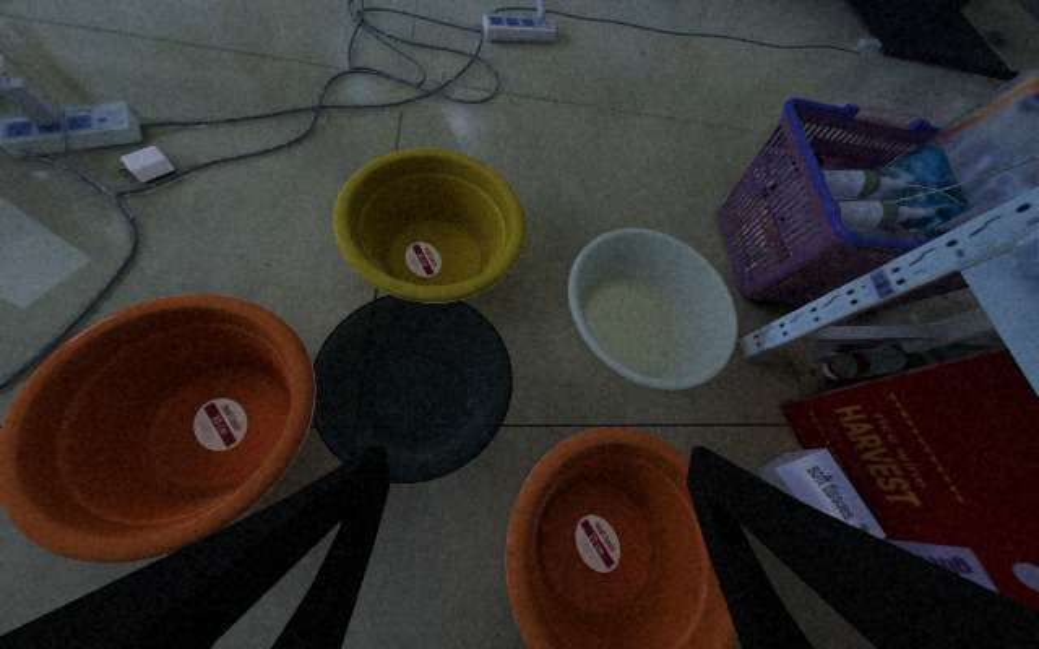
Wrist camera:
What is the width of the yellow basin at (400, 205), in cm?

Somewhere near 29.5 cm.

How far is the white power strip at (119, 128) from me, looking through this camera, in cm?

Around 65.5 cm.

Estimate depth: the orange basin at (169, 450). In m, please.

0.500 m or so.

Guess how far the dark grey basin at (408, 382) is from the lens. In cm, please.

Maybe 59.2 cm.

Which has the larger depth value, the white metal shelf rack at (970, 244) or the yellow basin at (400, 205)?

The yellow basin is more distant.

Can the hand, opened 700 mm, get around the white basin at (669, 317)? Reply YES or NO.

YES.

